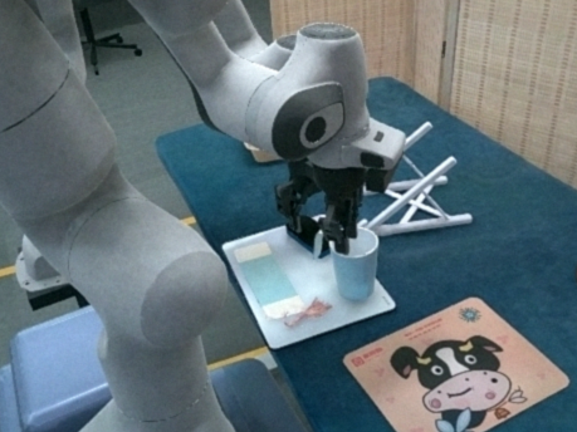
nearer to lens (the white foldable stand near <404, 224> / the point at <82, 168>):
The point at <82, 168>
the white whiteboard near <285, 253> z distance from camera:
113.7 cm
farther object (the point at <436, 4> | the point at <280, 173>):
The point at <436, 4>
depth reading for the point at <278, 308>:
101.6 cm
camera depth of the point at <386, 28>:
200.6 cm
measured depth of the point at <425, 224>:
115.7 cm
